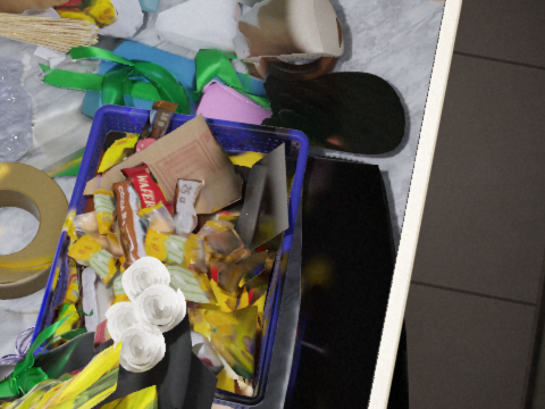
<question>How far does the large beige tape roll at pixel (35, 192) lie from the point of view of this shot? Measure in centimeters. Digits only.</question>
<answer>217</answer>
<question>How far into the scene is the brown tape roll at pixel (281, 67), counting from the camera? Measure in centimeters. Digits only.</question>
<answer>224</answer>
<question>What distance is the wrapped sweet at pixel (227, 275) from the camera at? Measure in centimeters. Digits only.</question>
<answer>208</answer>
<question>Looking at this photo, what's the depth of the point at (219, 211)? Measure in centimeters. Digits only.</question>
<answer>213</answer>
<question>Under 100 cm from the camera, the point at (282, 193)? Answer yes or no.</question>
<answer>No.</answer>
